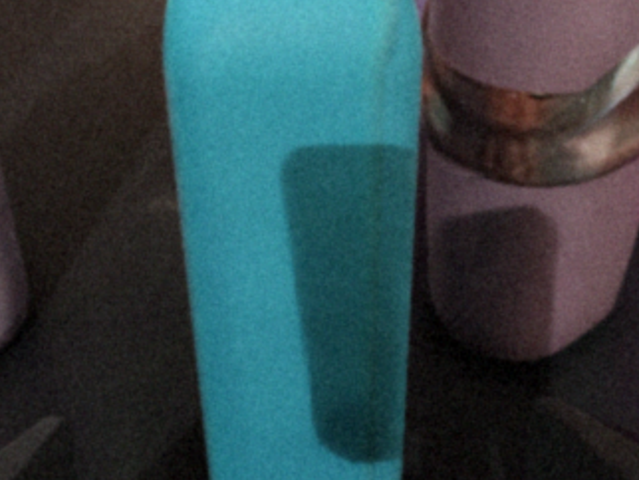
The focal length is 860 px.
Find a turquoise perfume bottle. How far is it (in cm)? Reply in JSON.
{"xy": [302, 419], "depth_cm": 13.5}
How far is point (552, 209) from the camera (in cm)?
17.8
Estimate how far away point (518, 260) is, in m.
0.18
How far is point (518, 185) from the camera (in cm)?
17.4
